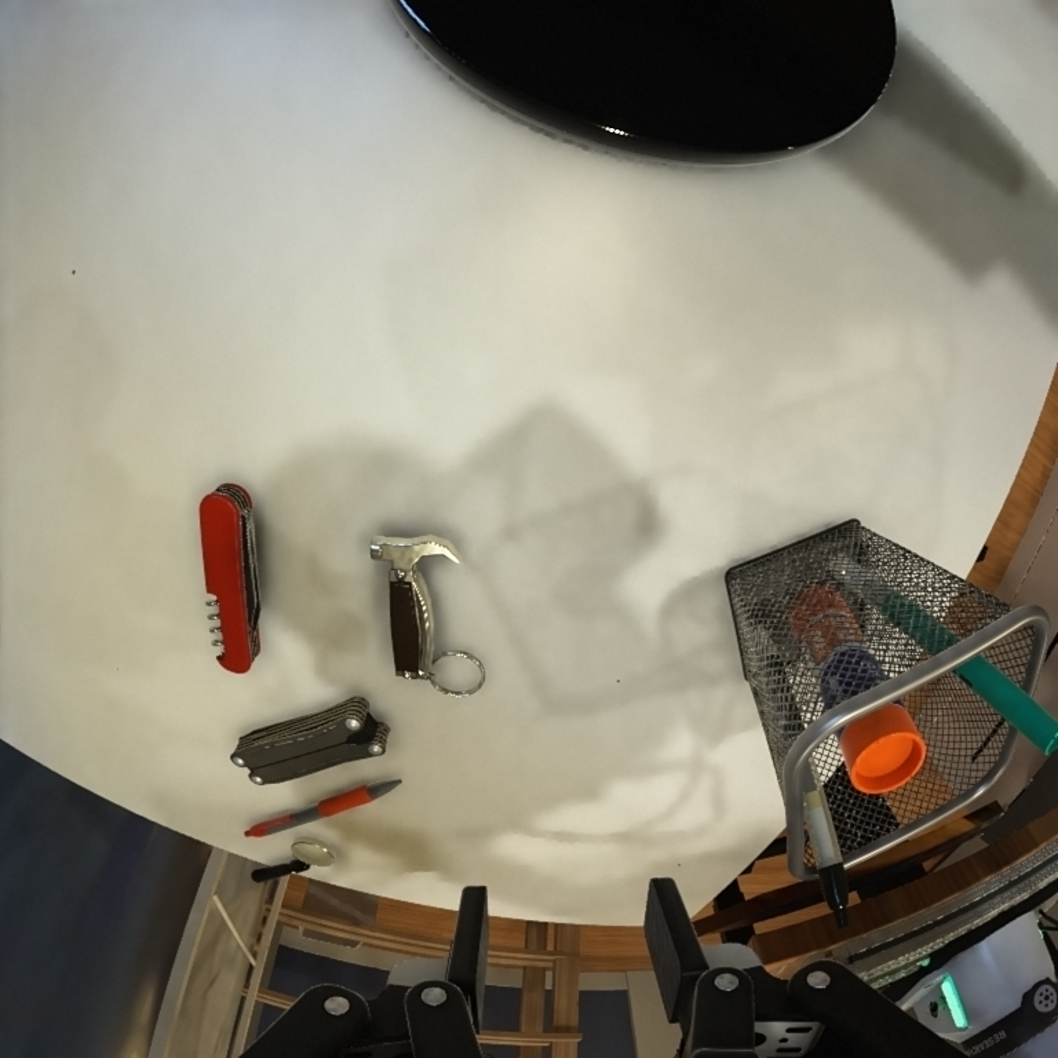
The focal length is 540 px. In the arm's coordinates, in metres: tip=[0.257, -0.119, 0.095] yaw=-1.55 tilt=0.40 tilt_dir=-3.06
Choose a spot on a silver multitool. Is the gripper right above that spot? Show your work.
Silver multitool: pixel (302, 736)
Where the gripper would land: (546, 649)
Offset right in the image ≈ -0.119 m
Offset up in the image ≈ -0.045 m
Image right, in the arm's axes = (cos(yaw), sin(yaw)) = (cos(-1.55), sin(-1.55)) = (0.021, -1.000)
Image up, in the arm's axes = (-sin(yaw), cos(yaw)) = (1.000, 0.021)
Move = offset right * image right + offset up * image up = -0.119 * (0.021, -1.000) + (-0.045) * (1.000, 0.021) = (-0.047, 0.118) m
Target = tip + move = (0.257, -0.119) + (-0.047, 0.118) = (0.210, -0.001) m
Distance to move = sqrt((-0.047)^2 + 0.118^2) = 0.127 m
Lined up (within 0.02 m)? 0.127 >= 0.02, so no
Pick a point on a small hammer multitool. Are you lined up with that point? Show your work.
Small hammer multitool: pixel (411, 644)
Where the gripper would land: (546, 649)
Offset right in the image ≈ -0.056 m
Offset up in the image ≈ 0.014 m
Image right, in the arm's axes = (cos(yaw), sin(yaw)) = (cos(-1.55), sin(-1.55)) = (0.021, -1.000)
Image up, in the arm's axes = (-sin(yaw), cos(yaw)) = (1.000, 0.021)
Move = offset right * image right + offset up * image up = -0.056 * (0.021, -1.000) + 0.014 * (1.000, 0.021) = (0.013, 0.056) m
Target = tip + move = (0.257, -0.119) + (0.013, 0.056) = (0.270, -0.063) m
Distance to move = sqrt(0.013^2 + 0.056^2) = 0.057 m
Lined up (within 0.02 m)? 0.057 >= 0.02, so no
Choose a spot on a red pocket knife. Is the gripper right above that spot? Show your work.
Red pocket knife: pixel (216, 511)
Where the gripper would land: (546, 649)
Offset right in the image ≈ -0.129 m
Offset up in the image ≈ 0.074 m
Image right, in the arm's axes = (cos(yaw), sin(yaw)) = (cos(-1.55), sin(-1.55)) = (0.021, -1.000)
Image up, in the arm's axes = (-sin(yaw), cos(yaw)) = (1.000, 0.021)
Move = offset right * image right + offset up * image up = -0.129 * (0.021, -1.000) + 0.074 * (1.000, 0.021) = (0.071, 0.131) m
Target = tip + move = (0.257, -0.119) + (0.071, 0.131) = (0.328, 0.012) m
Distance to move = sqrt(0.071^2 + 0.131^2) = 0.149 m
Lined up (within 0.02 m)? 0.149 >= 0.02, so no
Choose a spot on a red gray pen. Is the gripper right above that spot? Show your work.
Red gray pen: pixel (267, 825)
Where the gripper would land: (546, 649)
Offset right in the image ≈ -0.173 m
Offset up in the image ≈ -0.141 m
Image right, in the arm's axes = (cos(yaw), sin(yaw)) = (cos(-1.55), sin(-1.55)) = (0.021, -1.000)
Image up, in the arm's axes = (-sin(yaw), cos(yaw)) = (1.000, 0.021)
Move = offset right * image right + offset up * image up = -0.173 * (0.021, -1.000) + (-0.141) * (1.000, 0.021) = (-0.145, 0.170) m
Target = tip + move = (0.257, -0.119) + (-0.145, 0.170) = (0.112, 0.051) m
Distance to move = sqrt((-0.145)^2 + 0.170^2) = 0.223 m
Lined up (within 0.02 m)? 0.223 >= 0.02, so no
